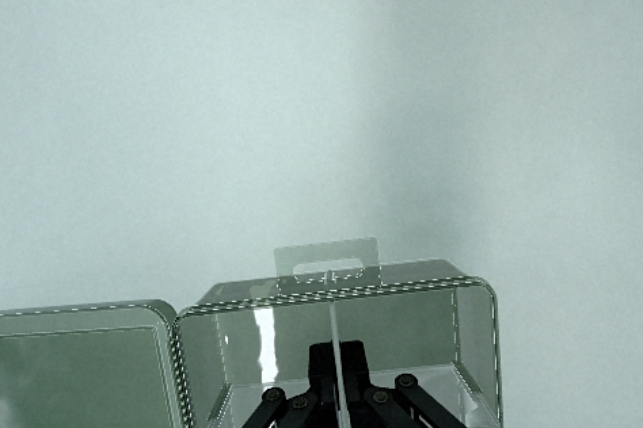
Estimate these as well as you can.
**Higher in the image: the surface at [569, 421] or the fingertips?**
the fingertips

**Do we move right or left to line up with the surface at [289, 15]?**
left

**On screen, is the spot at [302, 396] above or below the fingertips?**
below

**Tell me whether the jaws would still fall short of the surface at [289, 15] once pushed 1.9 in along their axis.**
yep

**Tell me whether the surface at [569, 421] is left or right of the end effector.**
right

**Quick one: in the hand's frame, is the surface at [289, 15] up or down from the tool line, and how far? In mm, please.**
115 mm up

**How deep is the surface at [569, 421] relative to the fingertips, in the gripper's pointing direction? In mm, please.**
around 11 mm

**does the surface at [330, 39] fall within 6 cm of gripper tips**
nope

